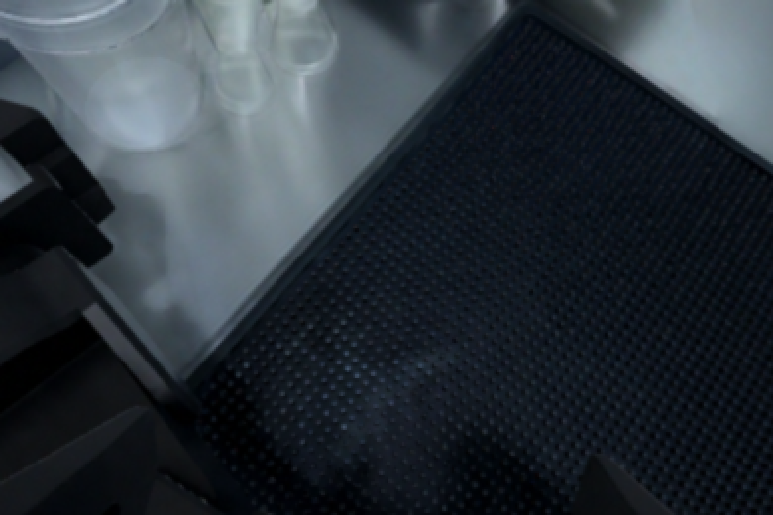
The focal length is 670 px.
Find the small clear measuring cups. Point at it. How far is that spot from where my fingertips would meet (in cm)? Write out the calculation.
Where the fingertips would meet: pixel (370, 459), depth: about 11.2 cm
Small clear measuring cups: pixel (314, 44), depth: about 41.1 cm
Ahead = object depth - fingertip depth = 41.1 - 11.2 = 29.9 cm
Right of the fingertips: about -5.2 cm
Down from the fingertips: about -17.7 cm
Total distance = sqrt(ahead^2 + right^2 + down^2) = sqrt(29.9^2 + (-5.2)^2 + (-17.7)^2) = 35.1 cm
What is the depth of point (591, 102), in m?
0.437
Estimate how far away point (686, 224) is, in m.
0.408
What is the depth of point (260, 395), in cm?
36.2
